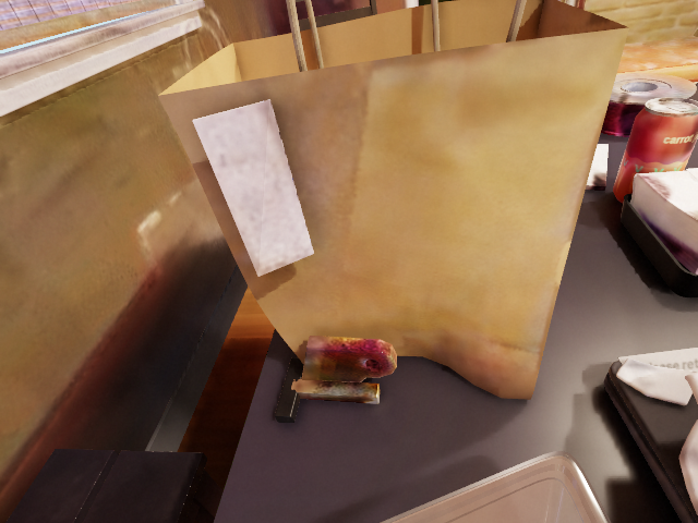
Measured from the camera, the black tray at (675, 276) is 37.9 centimetres away.
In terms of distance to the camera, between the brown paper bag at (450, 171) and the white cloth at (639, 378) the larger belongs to the white cloth.
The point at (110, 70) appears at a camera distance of 97.6 centimetres.
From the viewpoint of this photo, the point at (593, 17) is 17.8 centimetres away.
